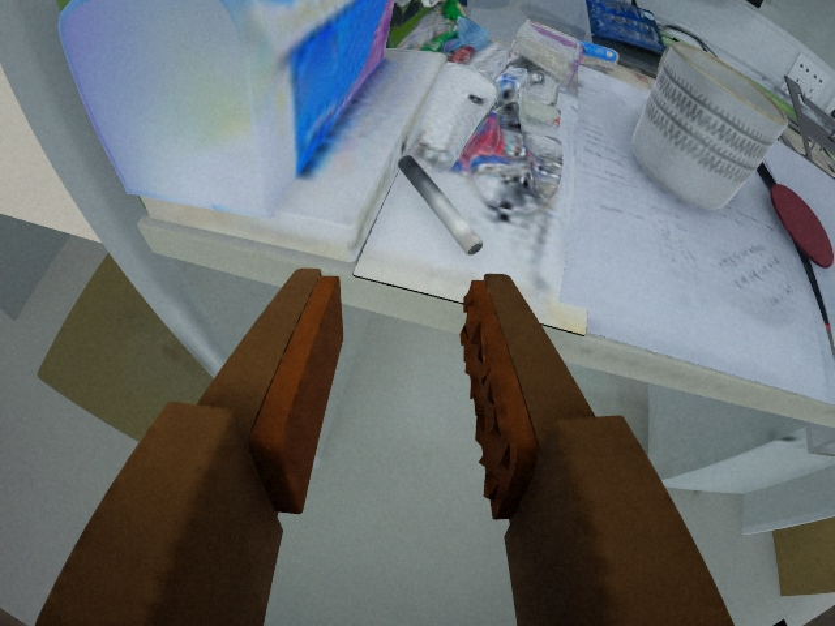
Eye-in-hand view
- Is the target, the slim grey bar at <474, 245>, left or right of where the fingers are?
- Easy: right.
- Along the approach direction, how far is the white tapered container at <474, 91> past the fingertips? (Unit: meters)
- Roughly 0.211 meters.
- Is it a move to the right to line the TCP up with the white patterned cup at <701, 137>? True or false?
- true
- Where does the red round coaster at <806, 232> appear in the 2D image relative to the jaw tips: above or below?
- In the 2D image, the red round coaster at <806, 232> is above the jaw tips.
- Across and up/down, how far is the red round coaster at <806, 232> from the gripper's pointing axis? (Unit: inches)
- To line the gripper up with the red round coaster at <806, 232> in its own frame, it should move 13.0 inches to the right and 0.7 inches down.
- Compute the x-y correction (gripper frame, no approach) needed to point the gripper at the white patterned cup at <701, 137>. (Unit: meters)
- To line the gripper up with the white patterned cup at <701, 137> in its own frame, it should move 0.165 meters to the right and 0.032 meters up.
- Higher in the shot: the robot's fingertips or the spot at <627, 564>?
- The robot's fingertips are higher in the shot.
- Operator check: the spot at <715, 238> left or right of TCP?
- Right, no doubt.
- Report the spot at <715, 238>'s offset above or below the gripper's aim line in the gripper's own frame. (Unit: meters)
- The up/down offset of the spot at <715, 238> from the tool axis, in the gripper's frame, is 0.029 meters down.
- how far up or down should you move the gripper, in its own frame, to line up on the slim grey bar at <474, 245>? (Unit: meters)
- In the end effector's frame, the vertical correction needed to align with the slim grey bar at <474, 245> is 0.027 meters down.
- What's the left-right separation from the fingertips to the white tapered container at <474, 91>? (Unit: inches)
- Roughly 1.6 inches to the right for the white tapered container at <474, 91>.
